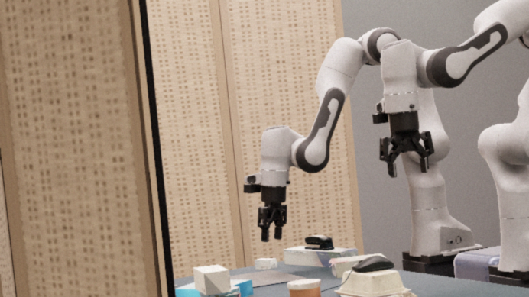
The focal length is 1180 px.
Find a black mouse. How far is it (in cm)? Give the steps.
Position in the image: (363, 266)
Edges: (351, 266), (390, 261)
Size in pixels = sqrt((390 - 351)^2 + (266 - 261)^2) = 39 px
Real size: about 10.0 cm
Distance = focal length * real size / size in pixels = 1180 * 10.0 / 39 = 302.6 cm
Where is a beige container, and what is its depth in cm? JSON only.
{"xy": [387, 282], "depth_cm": 295.7}
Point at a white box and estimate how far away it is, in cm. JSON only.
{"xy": [215, 275], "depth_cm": 293.6}
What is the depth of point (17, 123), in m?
2.31
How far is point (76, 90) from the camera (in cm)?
214.4
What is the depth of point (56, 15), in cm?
216.2
